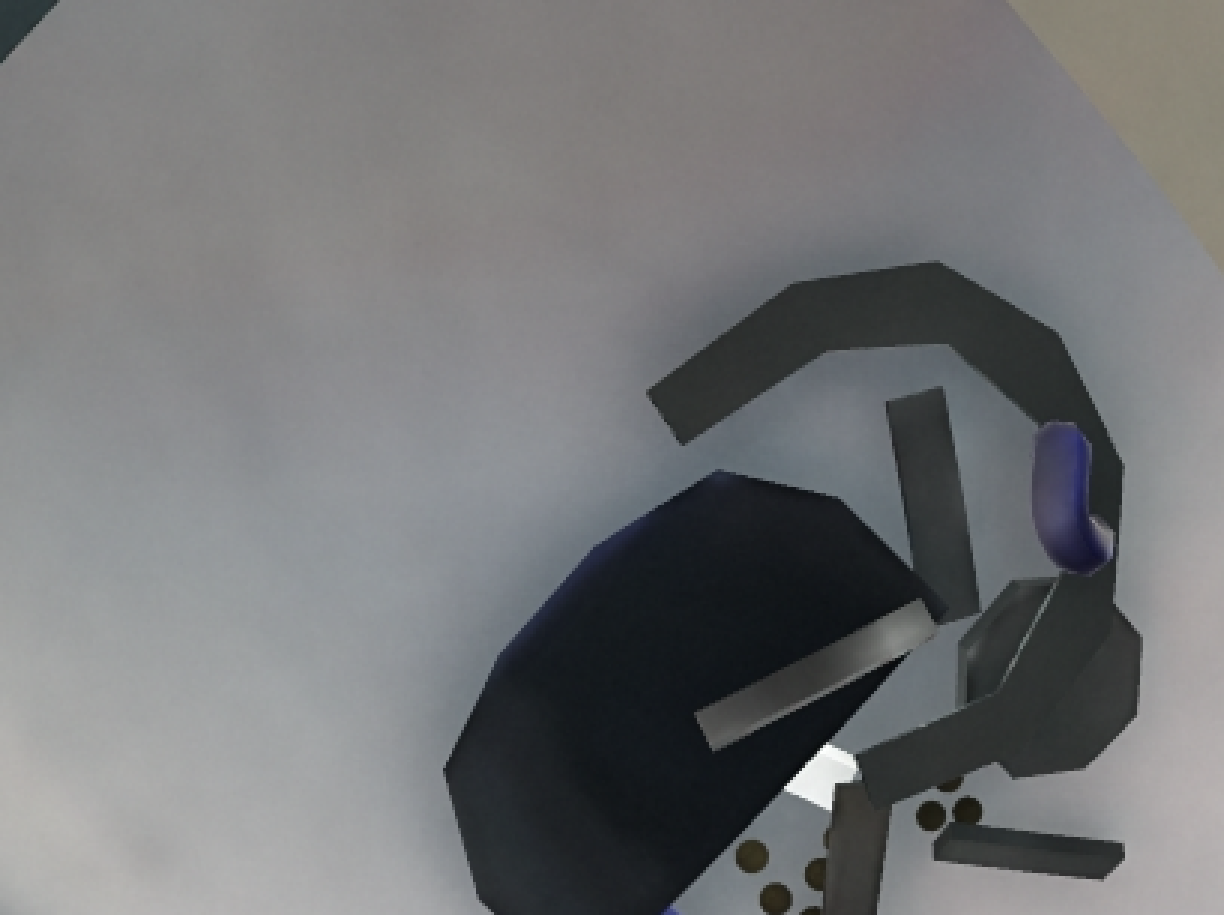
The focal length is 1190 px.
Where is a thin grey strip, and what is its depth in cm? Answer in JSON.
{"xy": [761, 701], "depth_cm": 10.3}
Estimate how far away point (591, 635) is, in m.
0.109
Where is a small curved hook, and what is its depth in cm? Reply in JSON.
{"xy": [1054, 515], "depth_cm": 10.0}
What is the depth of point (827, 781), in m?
0.115
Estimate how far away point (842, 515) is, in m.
0.109
